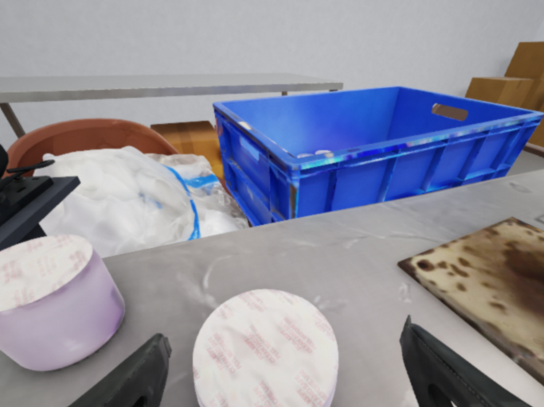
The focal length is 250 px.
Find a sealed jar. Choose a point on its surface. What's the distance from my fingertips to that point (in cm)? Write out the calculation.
Where the fingertips would meet: pixel (285, 339), depth ≈ 9.8 cm
Sealed jar: pixel (277, 382), depth ≈ 9.5 cm
Ahead = object depth - fingertip depth = 9.5 - 9.8 = -0.3 cm
Right of the fingertips ≈ -0.3 cm
Down from the fingertips ≈ 1.5 cm
Distance = sqrt(ahead^2 + right^2 + down^2) = sqrt((-0.3)^2 + (-0.3)^2 + 1.5^2) = 1.6 cm
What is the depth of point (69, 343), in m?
0.14
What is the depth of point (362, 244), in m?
0.26
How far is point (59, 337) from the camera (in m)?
0.14
